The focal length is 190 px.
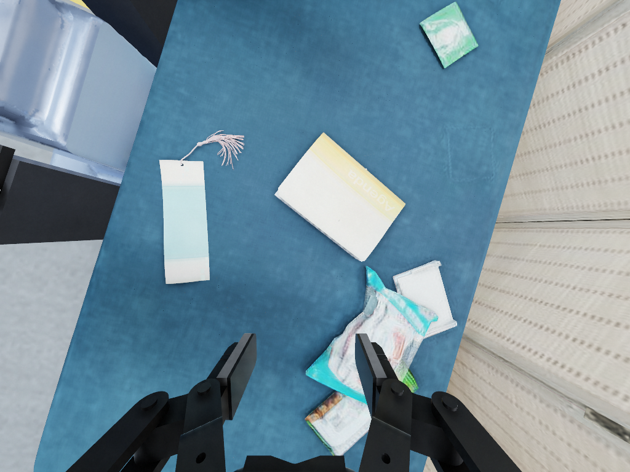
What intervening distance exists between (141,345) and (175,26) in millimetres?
546

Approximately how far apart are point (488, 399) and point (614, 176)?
66.4cm

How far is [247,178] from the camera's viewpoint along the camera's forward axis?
33.8 cm

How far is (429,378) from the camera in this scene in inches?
15.61

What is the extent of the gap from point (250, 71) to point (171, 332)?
0.48m

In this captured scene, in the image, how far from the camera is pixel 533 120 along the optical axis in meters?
0.56

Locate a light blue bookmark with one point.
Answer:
(190, 249)

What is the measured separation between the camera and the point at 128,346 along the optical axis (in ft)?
1.06

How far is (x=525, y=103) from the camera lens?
1.330 ft

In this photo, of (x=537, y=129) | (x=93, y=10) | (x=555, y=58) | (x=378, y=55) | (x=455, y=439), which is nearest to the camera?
(x=455, y=439)

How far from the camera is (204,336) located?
1.106 feet

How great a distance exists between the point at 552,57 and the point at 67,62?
3.503 feet

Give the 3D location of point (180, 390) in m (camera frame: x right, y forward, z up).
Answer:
(-0.240, 0.335, -0.276)

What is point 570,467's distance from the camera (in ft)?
1.23

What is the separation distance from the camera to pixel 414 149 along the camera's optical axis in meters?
0.38

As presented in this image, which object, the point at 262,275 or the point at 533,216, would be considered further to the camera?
the point at 533,216

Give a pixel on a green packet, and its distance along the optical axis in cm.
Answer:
(448, 26), 36.5 cm

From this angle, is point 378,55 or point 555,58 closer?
point 378,55

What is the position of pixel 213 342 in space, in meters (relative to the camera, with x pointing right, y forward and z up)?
(-0.184, 0.339, -0.193)
